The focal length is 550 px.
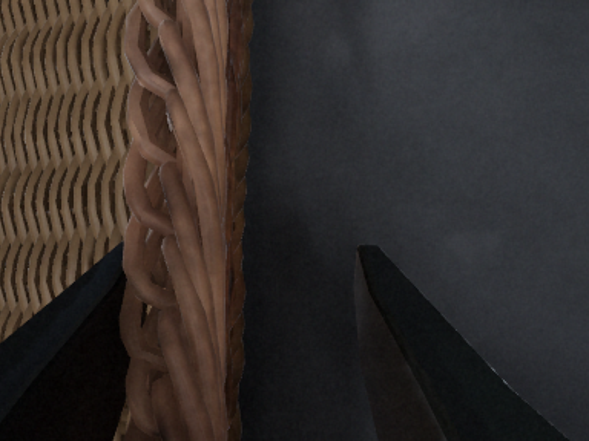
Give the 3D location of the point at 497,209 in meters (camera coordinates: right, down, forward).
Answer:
(0.043, -0.002, 0.116)

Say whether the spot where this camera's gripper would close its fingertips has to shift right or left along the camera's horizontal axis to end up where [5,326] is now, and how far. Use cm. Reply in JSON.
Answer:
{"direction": "left", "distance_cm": 8.2}

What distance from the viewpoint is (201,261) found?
0.076 meters

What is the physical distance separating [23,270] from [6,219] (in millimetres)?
17

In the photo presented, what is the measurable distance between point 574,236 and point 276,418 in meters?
0.080

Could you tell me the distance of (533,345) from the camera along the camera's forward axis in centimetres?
11.1

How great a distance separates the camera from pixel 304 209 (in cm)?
13.8

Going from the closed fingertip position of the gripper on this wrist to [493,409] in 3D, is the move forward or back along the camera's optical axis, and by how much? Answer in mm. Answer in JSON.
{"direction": "back", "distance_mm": 37}

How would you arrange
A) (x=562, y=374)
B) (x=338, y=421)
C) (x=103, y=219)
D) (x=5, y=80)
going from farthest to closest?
(x=5, y=80), (x=103, y=219), (x=338, y=421), (x=562, y=374)

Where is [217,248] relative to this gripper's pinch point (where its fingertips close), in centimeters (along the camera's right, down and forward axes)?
(-0.4, -0.2, -1.8)

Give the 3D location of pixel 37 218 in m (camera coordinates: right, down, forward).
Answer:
(-0.079, -0.001, 0.169)

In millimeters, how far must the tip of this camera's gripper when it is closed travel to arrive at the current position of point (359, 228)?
41

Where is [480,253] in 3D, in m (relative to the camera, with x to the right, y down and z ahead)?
(0.039, 0.007, 0.117)

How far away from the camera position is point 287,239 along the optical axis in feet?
0.457

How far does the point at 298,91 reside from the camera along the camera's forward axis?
0.462ft

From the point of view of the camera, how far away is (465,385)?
6.2cm

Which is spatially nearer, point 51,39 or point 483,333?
point 483,333

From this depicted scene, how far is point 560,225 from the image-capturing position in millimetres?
110

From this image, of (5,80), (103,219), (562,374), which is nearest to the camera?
(562,374)

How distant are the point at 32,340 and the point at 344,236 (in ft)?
0.259

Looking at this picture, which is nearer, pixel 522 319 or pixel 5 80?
pixel 522 319

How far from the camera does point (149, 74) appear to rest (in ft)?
0.263

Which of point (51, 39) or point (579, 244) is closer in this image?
point (579, 244)

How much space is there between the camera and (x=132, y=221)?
0.082 metres

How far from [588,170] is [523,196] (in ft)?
0.041

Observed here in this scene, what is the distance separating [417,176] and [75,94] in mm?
103

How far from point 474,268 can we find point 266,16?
0.085 m
